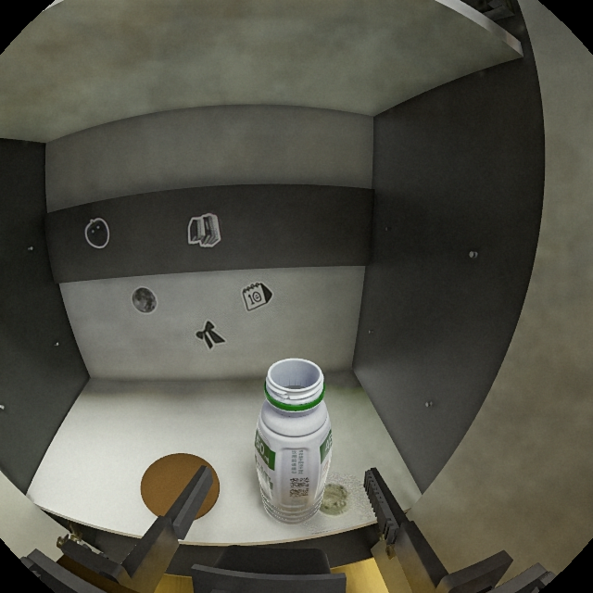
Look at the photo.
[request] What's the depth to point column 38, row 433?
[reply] About 0.20 metres
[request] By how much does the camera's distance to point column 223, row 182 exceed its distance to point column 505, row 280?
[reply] About 0.16 metres
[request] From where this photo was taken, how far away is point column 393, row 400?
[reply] About 0.31 metres
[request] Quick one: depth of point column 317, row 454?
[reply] About 0.15 metres
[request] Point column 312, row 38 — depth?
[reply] About 0.12 metres
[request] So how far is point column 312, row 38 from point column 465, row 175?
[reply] About 0.16 metres
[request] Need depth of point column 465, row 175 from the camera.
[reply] About 0.17 metres
